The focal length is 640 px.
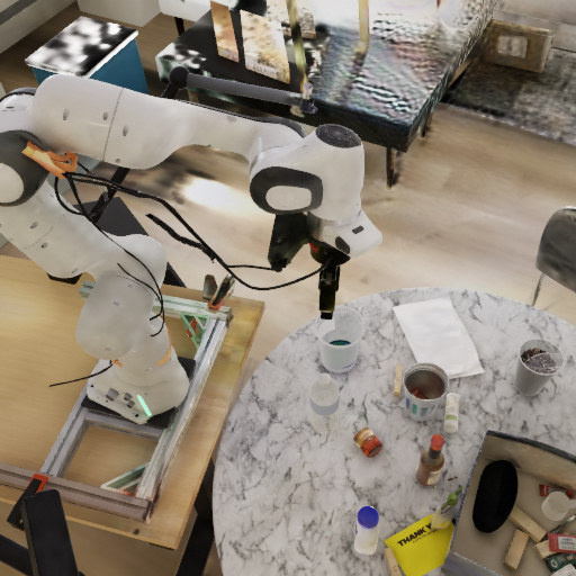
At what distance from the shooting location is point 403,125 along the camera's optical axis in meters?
2.649

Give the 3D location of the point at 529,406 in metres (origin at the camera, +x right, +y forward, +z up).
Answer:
(0.552, 1.461, -0.271)

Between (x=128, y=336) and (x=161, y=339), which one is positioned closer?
(x=128, y=336)

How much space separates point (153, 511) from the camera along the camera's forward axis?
1.291m

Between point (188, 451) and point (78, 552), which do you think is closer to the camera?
point (188, 451)

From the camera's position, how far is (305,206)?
97.4 cm

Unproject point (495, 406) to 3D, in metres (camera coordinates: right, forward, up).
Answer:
(0.476, 1.465, -0.272)

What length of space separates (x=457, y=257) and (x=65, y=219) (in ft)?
6.646

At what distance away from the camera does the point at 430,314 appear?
1.632 meters

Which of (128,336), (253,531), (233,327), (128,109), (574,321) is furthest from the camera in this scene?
(574,321)

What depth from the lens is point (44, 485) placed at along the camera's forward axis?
129.7 centimetres

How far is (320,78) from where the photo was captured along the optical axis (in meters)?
2.851

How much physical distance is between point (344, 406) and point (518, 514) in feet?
1.394

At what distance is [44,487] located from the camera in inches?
51.16

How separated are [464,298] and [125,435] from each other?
0.905 m

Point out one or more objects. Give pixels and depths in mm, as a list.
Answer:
- black case (487,518): 1274 mm
- dark filled cup (538,374): 1380 mm
- white paper napkin (429,330): 1602 mm

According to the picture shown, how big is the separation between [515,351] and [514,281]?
1162 millimetres

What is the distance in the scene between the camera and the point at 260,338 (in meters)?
2.517
